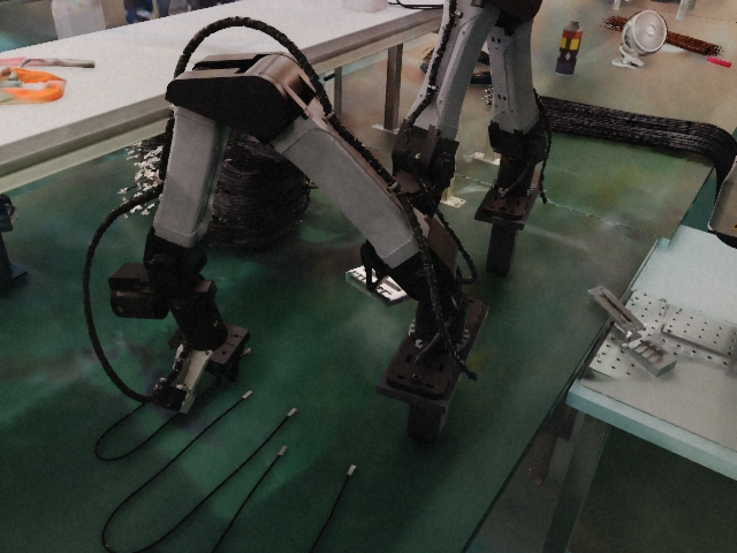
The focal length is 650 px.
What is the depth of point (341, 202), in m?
0.708
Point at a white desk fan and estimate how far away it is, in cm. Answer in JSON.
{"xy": [647, 40], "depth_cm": 241.5}
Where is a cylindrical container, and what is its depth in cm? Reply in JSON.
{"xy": [570, 33], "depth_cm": 229.6}
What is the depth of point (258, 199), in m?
1.247
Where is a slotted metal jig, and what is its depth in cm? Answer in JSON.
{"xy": [641, 351], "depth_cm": 108.4}
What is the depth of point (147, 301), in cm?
83.9
